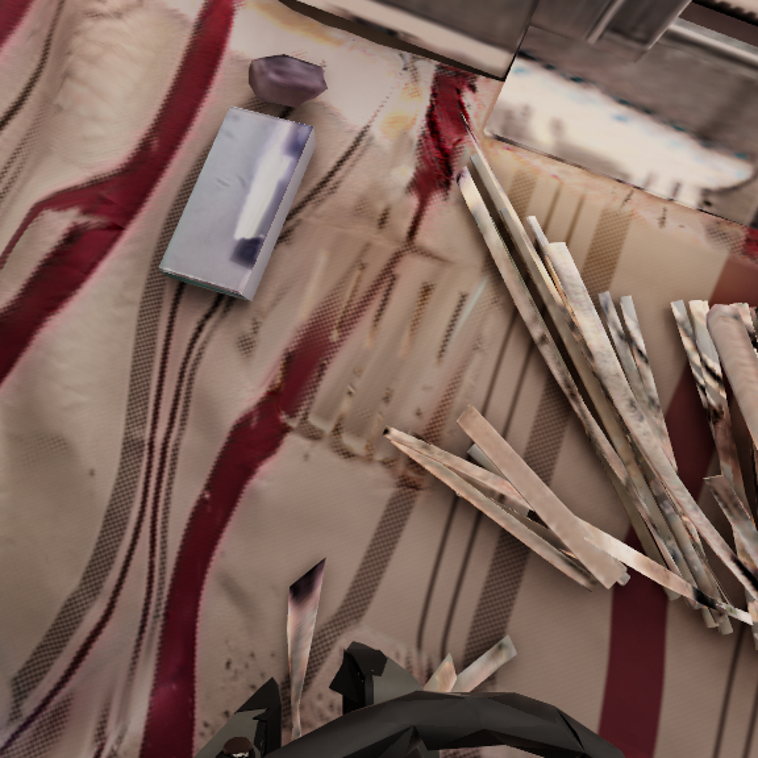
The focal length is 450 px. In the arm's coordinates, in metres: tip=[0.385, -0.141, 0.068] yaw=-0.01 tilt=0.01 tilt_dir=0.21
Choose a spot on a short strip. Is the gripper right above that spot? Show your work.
Short strip: at (299, 625)
Spot straight below the gripper: (308, 661)
Error right in the picture ≈ -0.004 m
Error up in the picture ≈ 0.016 m
Picture right, in the arm's axes = (cos(yaw), sin(yaw)) = (cos(-0.01), sin(-0.01)) = (1.000, -0.010)
Picture up, in the arm's axes = (-sin(yaw), cos(yaw)) = (0.010, 1.000)
Move = error right × picture right + error up × picture up = -0.004 × (1.000, -0.010) + 0.016 × (0.010, 1.000) = (-0.004, 0.016) m
New position = tip + move = (0.385, -0.141) + (-0.004, 0.016) = (0.381, -0.125) m
Distance to move = √((-0.004)² + 0.016²) = 0.016 m
Lined up (within 0.02 m)? 0.016 < 0.02, so yes
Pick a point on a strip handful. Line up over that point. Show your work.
Strip handful: at (642, 479)
Spot straight below the gripper: (308, 661)
Error right in the picture ≈ 0.153 m
Error up in the picture ≈ 0.083 m
Picture right, in the arm's axes = (cos(yaw), sin(yaw)) = (cos(-0.01), sin(-0.01)) = (1.000, -0.010)
Picture up, in the arm's axes = (-sin(yaw), cos(yaw)) = (0.010, 1.000)
Move = error right × picture right + error up × picture up = 0.153 × (1.000, -0.010) + 0.083 × (0.010, 1.000) = (0.154, 0.081) m
New position = tip + move = (0.385, -0.141) + (0.154, 0.081) = (0.539, -0.060) m
Distance to move = √(0.154² + 0.081²) = 0.174 m
Lined up before moving (within 0.02 m)? 0.174 ≥ 0.02, so no
